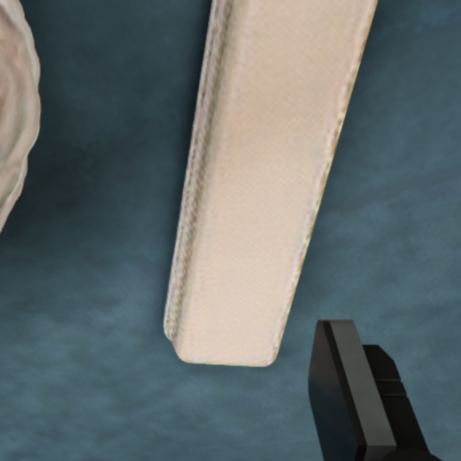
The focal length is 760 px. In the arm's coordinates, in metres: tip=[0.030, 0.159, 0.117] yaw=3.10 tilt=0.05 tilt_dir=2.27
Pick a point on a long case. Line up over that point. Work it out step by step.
Long case: pixel (286, 140)
Where the gripper would land: (129, 94)
Error right in the picture: about 0.051 m
Error up in the picture: about -0.006 m
Picture right, in the arm's axes = (cos(yaw), sin(yaw)) = (cos(3.10), sin(3.10)) = (-0.999, 0.042)
Picture up, in the arm's axes = (-sin(yaw), cos(yaw)) = (-0.042, -0.999)
Move = error right * picture right + error up * picture up = 0.051 * (-0.999, 0.042) + (-0.006) * (-0.042, -0.999) = (-0.051, 0.008) m
Goal = tip + move = (0.030, 0.159) + (-0.051, 0.008) = (-0.021, 0.167) m
Distance to move = sqrt((-0.051)^2 + 0.008^2) = 0.052 m
Already lined up (within 0.02 m)? 0.052 >= 0.02, so no
